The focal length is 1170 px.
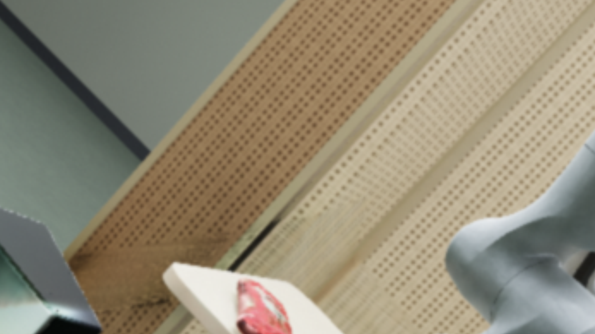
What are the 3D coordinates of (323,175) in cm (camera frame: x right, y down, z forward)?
(5.3, 1.8, 244.8)

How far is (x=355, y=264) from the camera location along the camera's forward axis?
2.90 meters

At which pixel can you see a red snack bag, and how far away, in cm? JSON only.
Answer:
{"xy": [266, 310], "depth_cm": 182.2}

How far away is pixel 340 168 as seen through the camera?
245.8 centimetres

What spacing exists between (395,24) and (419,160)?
0.40 m

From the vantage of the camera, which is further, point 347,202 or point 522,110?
point 522,110

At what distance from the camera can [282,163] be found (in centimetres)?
250.1

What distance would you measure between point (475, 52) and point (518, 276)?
115.6cm

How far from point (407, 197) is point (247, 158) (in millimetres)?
480

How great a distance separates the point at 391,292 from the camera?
2964mm

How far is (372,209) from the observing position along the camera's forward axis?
276.7cm

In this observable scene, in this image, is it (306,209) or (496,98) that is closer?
(306,209)

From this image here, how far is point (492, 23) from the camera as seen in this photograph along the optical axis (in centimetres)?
246.2

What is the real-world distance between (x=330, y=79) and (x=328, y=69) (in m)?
0.03

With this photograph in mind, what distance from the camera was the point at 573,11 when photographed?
2765 mm

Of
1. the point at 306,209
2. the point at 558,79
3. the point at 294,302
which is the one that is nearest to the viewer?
the point at 294,302

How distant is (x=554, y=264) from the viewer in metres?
1.45

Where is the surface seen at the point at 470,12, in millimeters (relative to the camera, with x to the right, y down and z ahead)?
(348, -312, 2405)
